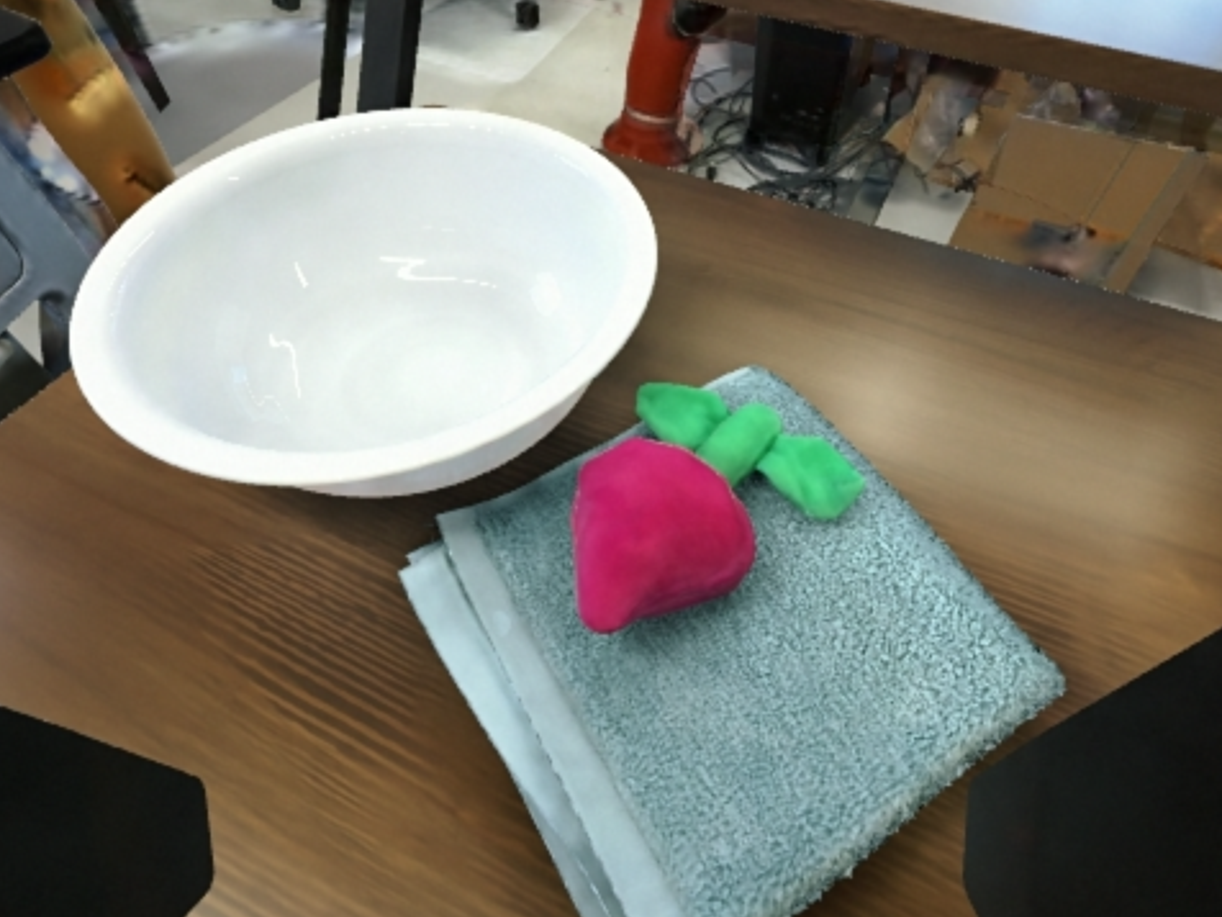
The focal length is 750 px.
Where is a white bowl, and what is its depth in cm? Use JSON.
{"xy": [278, 301], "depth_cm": 33.9}
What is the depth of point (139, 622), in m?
0.270
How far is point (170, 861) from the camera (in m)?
0.069
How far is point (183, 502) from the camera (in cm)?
30.1
